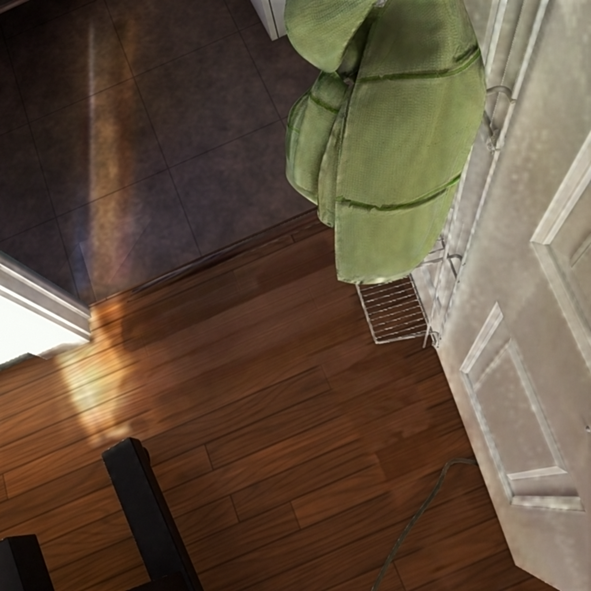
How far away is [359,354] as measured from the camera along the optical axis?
4.000ft

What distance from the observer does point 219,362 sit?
4.128 ft

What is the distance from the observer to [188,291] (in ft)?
4.343

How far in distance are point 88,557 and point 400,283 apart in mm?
859

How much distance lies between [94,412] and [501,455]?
0.848 m

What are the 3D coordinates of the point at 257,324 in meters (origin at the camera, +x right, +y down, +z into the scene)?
(-0.085, 0.064, 1.274)

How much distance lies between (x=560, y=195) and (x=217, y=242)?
1.018m

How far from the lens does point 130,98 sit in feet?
4.965

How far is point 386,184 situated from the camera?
15.97 inches

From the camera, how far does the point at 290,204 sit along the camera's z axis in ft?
4.451

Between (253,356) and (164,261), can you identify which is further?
(164,261)

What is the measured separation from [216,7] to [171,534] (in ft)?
4.329

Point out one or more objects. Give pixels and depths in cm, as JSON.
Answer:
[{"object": "green cloth towel", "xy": [388, 119], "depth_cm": 39.0}]

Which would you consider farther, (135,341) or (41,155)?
(41,155)

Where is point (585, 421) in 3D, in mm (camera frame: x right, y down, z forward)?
(242, 105, 482)

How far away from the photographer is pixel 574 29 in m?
0.320

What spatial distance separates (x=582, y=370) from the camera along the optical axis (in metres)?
0.456

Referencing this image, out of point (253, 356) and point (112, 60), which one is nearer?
point (253, 356)
